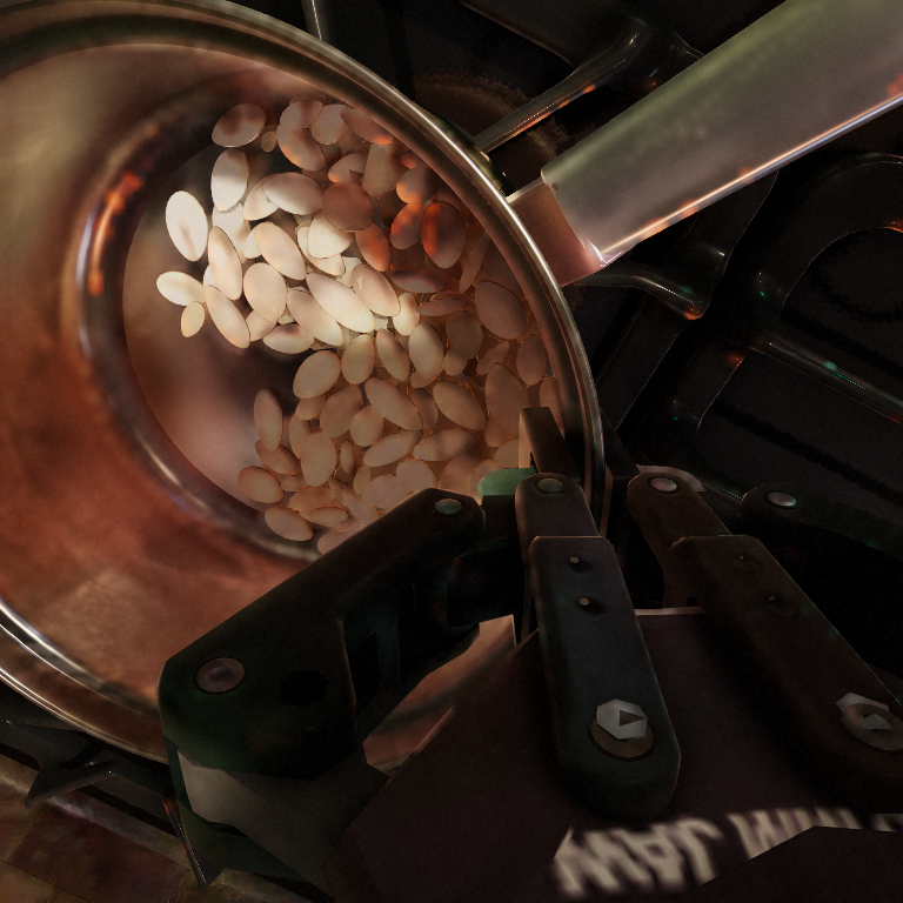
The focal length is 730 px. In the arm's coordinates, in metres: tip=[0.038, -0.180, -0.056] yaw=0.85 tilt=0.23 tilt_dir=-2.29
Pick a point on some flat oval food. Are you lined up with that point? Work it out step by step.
Flat oval food: pixel (350, 200)
Spot straight below the gripper: (564, 384)
Offset right in the picture: about -0.063 m
Offset up in the picture: about 0.047 m
Picture right, in the arm's axes = (cos(yaw), sin(yaw)) = (cos(0.85), sin(0.85)) = (0.660, 0.751)
Picture up, in the arm's axes = (-sin(yaw), cos(yaw)) = (-0.751, 0.660)
Move = offset right * picture right + offset up * picture up = -0.063 * (0.660, 0.751) + 0.047 * (-0.751, 0.660) = (-0.077, -0.016) m
New position = tip + move = (0.038, -0.180) + (-0.077, -0.016) = (-0.039, -0.196) m
Distance to move = sqrt((-0.077)^2 + (-0.016)^2) = 0.079 m
Lined up (within 0.02 m)? 0.079 >= 0.02, so no
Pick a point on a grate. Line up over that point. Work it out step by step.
Grate: pixel (762, 286)
Spot straight below the gripper: (564, 384)
Offset right in the picture: about 0.061 m
Offset up in the picture: about 0.019 m
Picture right, in the arm's axes = (cos(yaw), sin(yaw)) = (cos(0.85), sin(0.85)) = (0.660, 0.751)
Picture up, in the arm's axes = (-sin(yaw), cos(yaw)) = (-0.751, 0.660)
Move = offset right * picture right + offset up * picture up = 0.061 * (0.660, 0.751) + 0.019 * (-0.751, 0.660) = (0.026, 0.058) m
New position = tip + move = (0.038, -0.180) + (0.026, 0.058) = (0.064, -0.122) m
Distance to move = sqrt(0.026^2 + 0.058^2) = 0.064 m
Lined up before moving (within 0.02 m)? 0.064 >= 0.02, so no
